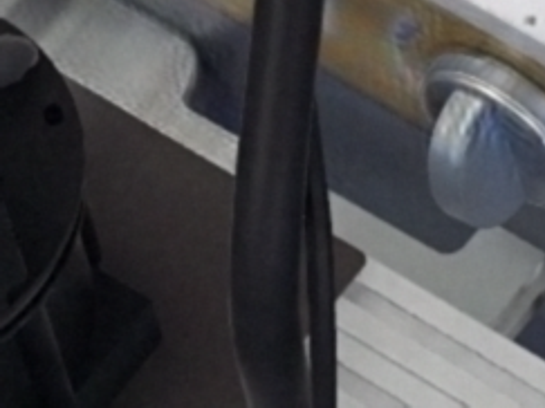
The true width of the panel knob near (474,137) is 1.2 inches.
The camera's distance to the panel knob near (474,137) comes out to 40.8 inches.
